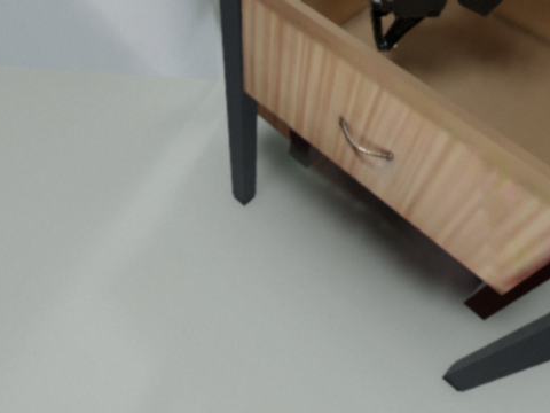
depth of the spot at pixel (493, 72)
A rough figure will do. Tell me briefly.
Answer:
Estimated at 0.63 m.
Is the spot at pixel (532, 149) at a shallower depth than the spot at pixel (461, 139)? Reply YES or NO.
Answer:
NO
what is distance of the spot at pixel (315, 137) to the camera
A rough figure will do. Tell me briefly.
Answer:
Its depth is about 0.56 m.
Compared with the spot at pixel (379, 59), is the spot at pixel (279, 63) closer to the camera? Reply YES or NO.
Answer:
NO
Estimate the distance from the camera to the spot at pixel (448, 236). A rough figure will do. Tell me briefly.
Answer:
It's roughly 0.49 m from the lens.
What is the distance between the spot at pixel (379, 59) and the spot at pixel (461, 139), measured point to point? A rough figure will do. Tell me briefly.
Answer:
I'd say 0.10 m.
